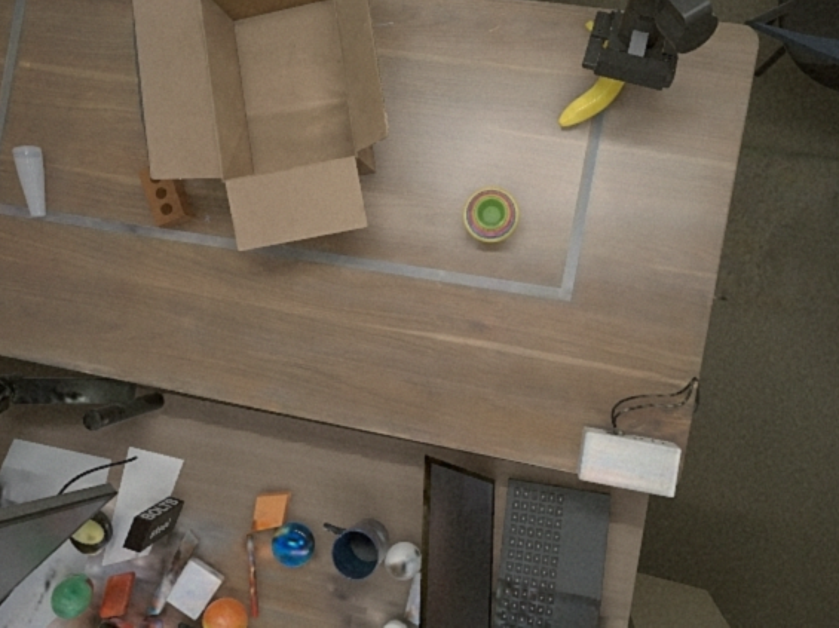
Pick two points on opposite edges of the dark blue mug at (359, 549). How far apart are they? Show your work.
True size ≈ 10.5 cm
Edge pixels: (331, 552), (389, 546)
Size in pixels = sqrt((389 - 331)^2 + (552 - 546)^2) = 58 px
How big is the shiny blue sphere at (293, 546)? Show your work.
True size ≈ 7.9 cm
Edge pixels: (293, 522), (293, 567)
Size in pixels = 567 - 522 = 45 px
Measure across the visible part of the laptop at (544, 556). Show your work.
True size ≈ 18.2 cm
Edge pixels: (500, 552), (604, 563)
Size in pixels = sqrt((604 - 500)^2 + (563 - 552)^2) = 105 px
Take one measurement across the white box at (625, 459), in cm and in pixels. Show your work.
True size ≈ 14.4 cm
Edge pixels: (579, 450), (678, 470)
Size in pixels = sqrt((678 - 579)^2 + (470 - 450)^2) = 101 px
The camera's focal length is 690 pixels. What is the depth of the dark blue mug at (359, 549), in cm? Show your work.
Distance = focal length * true size / size in pixels = 690 * 10.5 / 58 = 124.9 cm
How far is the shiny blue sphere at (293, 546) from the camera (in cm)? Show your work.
Distance = focal length * true size / size in pixels = 690 * 7.9 / 45 = 121.1 cm
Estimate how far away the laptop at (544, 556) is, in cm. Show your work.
Distance = focal length * true size / size in pixels = 690 * 18.2 / 105 = 119.6 cm
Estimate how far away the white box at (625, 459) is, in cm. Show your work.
Distance = focal length * true size / size in pixels = 690 * 14.4 / 101 = 98.4 cm
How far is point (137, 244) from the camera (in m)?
1.20
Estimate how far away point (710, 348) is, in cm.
191.1
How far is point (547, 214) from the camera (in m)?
1.10
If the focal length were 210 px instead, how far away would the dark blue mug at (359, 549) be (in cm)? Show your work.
Distance = focal length * true size / size in pixels = 210 * 10.5 / 58 = 38.0 cm
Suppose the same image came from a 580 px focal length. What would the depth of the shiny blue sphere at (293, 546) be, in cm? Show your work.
Distance = focal length * true size / size in pixels = 580 * 7.9 / 45 = 101.8 cm
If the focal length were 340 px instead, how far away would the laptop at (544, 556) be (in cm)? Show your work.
Distance = focal length * true size / size in pixels = 340 * 18.2 / 105 = 58.9 cm
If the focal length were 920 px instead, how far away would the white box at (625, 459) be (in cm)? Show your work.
Distance = focal length * true size / size in pixels = 920 * 14.4 / 101 = 131.2 cm
